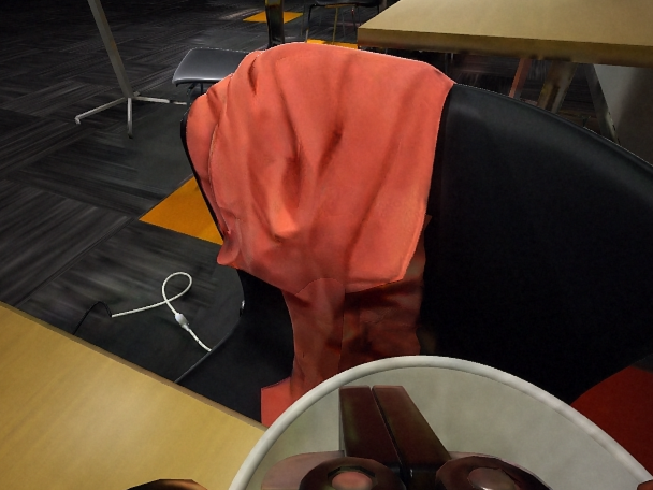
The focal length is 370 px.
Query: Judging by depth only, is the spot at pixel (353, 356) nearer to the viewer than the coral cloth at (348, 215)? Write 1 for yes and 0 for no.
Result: 0
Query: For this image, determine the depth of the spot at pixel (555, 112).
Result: 119.8 cm
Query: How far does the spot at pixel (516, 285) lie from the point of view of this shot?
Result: 32.9 cm
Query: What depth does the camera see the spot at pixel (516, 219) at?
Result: 30.7 cm
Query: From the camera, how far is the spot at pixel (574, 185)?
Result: 26.7 cm
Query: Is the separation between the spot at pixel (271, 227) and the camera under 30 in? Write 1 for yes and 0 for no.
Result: 1
